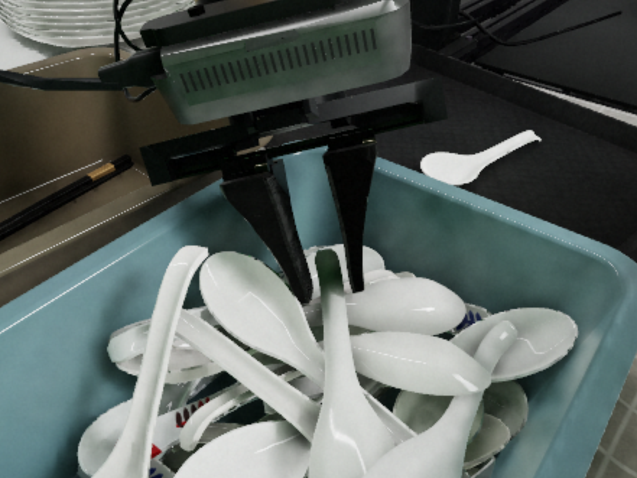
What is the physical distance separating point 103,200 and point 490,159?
1.102 ft

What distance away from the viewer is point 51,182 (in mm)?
468

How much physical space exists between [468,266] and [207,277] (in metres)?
0.146

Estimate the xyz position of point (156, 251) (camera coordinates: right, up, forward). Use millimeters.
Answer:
(-81, -8, 274)

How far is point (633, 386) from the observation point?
0.300 meters

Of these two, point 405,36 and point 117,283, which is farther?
point 117,283

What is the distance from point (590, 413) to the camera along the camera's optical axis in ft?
0.610

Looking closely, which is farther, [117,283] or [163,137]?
[163,137]

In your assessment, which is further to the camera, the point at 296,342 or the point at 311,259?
the point at 311,259

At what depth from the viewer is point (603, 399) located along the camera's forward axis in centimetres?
19.1

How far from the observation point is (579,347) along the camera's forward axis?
9.87 inches

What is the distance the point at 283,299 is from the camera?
27.8 centimetres

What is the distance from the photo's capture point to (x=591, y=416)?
0.607ft

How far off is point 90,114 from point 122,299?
0.892ft

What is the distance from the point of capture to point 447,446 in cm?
20.0

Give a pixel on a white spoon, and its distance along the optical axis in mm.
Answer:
(348, 438), 205 mm

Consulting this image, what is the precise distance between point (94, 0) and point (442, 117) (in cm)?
58.5

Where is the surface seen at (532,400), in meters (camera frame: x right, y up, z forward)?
(0.117, -0.088, 0.278)
